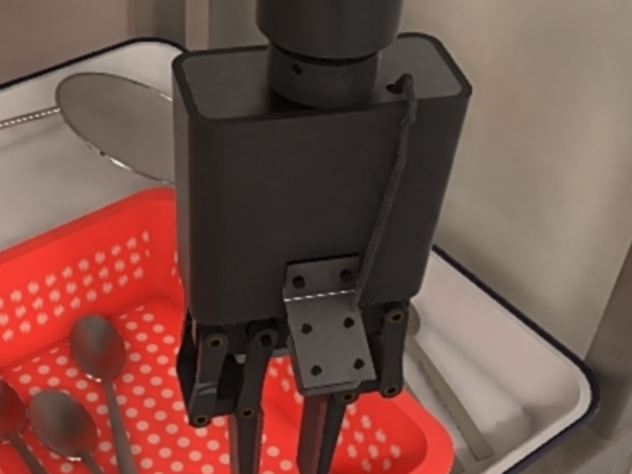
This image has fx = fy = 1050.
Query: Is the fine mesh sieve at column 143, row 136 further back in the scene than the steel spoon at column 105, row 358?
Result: yep
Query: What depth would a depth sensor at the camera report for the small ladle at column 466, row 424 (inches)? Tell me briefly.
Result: The distance from the camera to the small ladle at column 466, row 424 is 26.2 inches.
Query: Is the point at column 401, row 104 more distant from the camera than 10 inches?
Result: yep
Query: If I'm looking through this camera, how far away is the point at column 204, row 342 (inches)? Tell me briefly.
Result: The camera sees the point at column 204, row 342 at a depth of 15.7 inches.
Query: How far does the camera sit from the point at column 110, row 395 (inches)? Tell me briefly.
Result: The point at column 110, row 395 appears at a camera distance of 25.2 inches.
